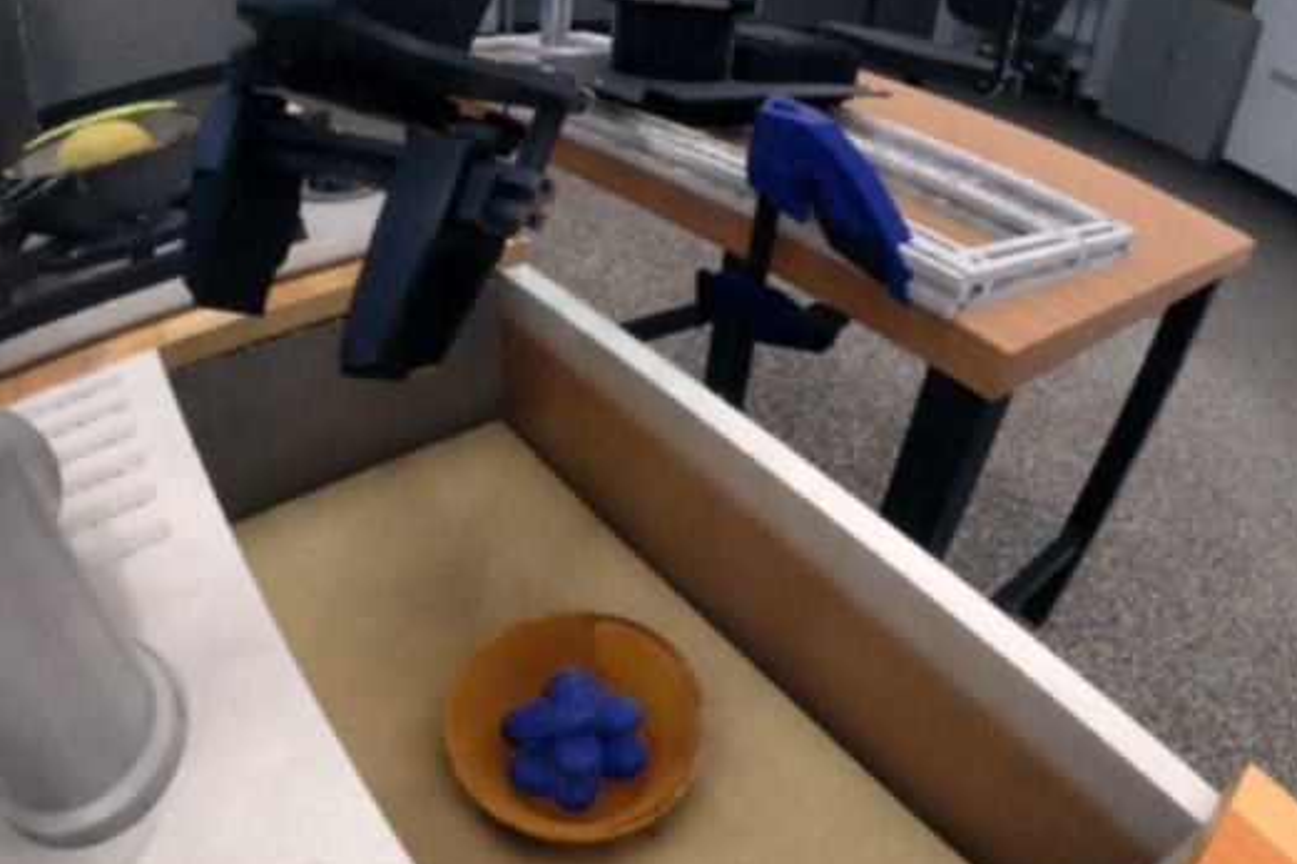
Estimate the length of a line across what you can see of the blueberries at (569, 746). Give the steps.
Physical size: about 4.5 cm
Edge pixels: (515, 790), (629, 698)
Apparent size = sqrt((629 - 515)^2 + (790 - 698)^2) = 146 px
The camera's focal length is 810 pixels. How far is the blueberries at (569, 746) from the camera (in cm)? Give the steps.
Distance from the camera = focal length * physical size / apparent size = 810 * 4.5 / 146 = 25.0 cm
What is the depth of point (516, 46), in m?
0.67
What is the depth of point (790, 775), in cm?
25.6
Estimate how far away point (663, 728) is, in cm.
25.6
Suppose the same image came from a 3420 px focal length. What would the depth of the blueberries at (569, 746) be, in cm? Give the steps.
Distance from the camera = focal length * physical size / apparent size = 3420 * 4.5 / 146 = 105.4 cm
